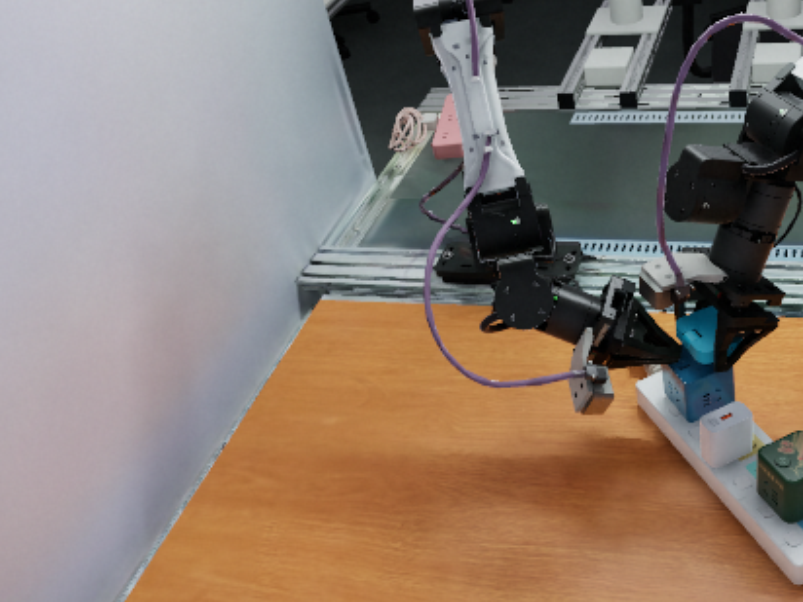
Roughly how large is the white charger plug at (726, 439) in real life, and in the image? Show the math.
True size ~ 6.0 cm
Endpoints: (726, 405), (726, 463)
Apparent size = 463 - 405 = 58 px
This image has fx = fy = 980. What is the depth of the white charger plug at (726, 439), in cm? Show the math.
Distance = focal length * true size / apparent size = 980 * 6.0 / 58 = 101.4 cm
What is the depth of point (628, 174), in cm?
153.8
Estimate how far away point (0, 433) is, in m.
0.93
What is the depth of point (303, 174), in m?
1.44
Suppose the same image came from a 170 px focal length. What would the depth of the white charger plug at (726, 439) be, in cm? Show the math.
Distance = focal length * true size / apparent size = 170 * 6.0 / 58 = 17.6 cm
